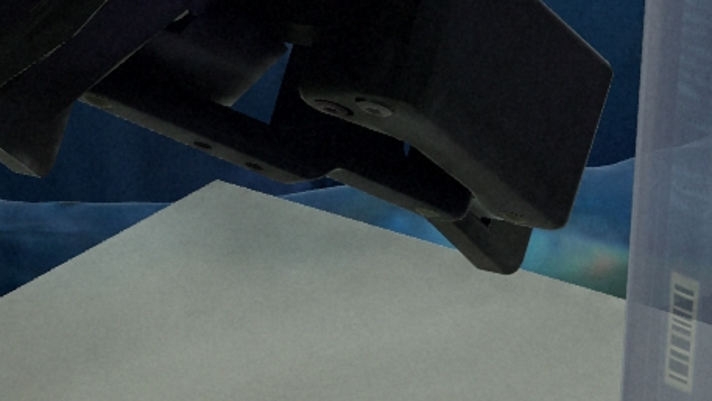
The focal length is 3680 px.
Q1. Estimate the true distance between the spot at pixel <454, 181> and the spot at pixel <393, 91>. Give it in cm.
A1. About 5.7 cm apart.

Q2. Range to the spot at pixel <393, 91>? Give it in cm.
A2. 51.5 cm or so.

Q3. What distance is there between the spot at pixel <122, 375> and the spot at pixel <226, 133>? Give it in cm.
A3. About 46.7 cm, straight-line.

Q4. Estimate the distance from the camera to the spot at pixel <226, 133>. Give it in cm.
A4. Looks like 55.4 cm.

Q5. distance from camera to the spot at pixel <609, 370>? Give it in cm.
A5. 102.7 cm, roughly.

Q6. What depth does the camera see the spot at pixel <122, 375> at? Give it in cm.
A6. 101.5 cm or so.

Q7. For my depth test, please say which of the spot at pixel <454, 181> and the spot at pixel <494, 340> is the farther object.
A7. Farther: the spot at pixel <494, 340>

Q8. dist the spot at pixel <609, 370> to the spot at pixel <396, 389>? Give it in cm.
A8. ~6.2 cm

